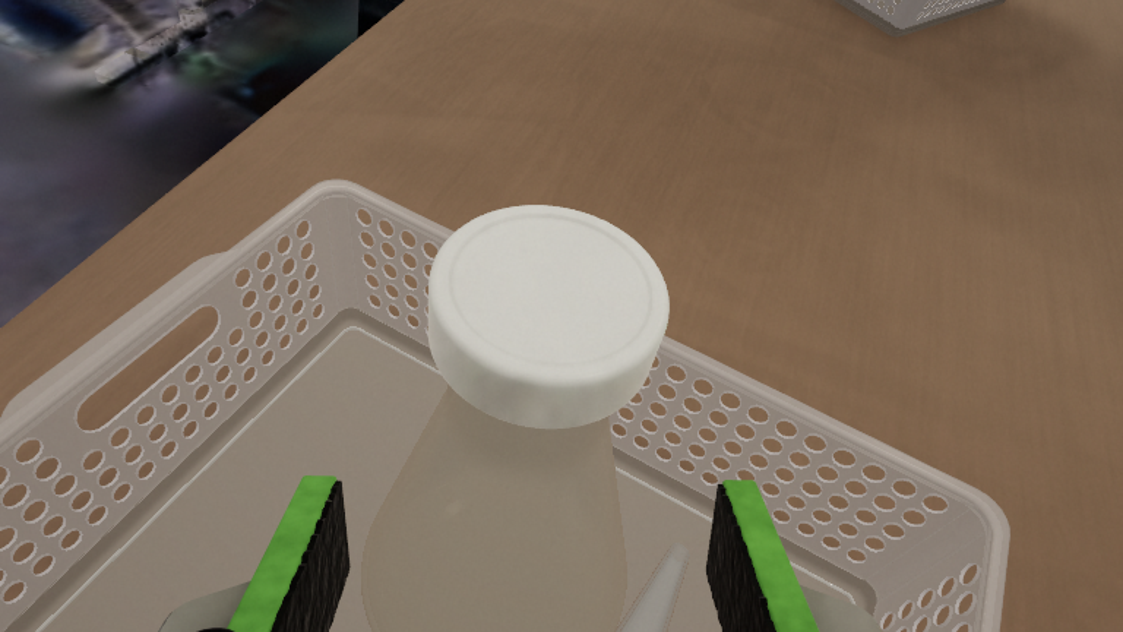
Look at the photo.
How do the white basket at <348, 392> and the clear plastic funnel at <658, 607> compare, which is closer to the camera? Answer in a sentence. The clear plastic funnel is closer.
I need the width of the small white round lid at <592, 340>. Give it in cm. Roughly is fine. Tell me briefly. Approximately 5 centimetres.
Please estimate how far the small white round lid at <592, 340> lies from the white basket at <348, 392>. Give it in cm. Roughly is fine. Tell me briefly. Close to 21 centimetres.
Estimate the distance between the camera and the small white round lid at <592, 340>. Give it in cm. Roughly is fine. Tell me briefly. 16 centimetres from the camera.
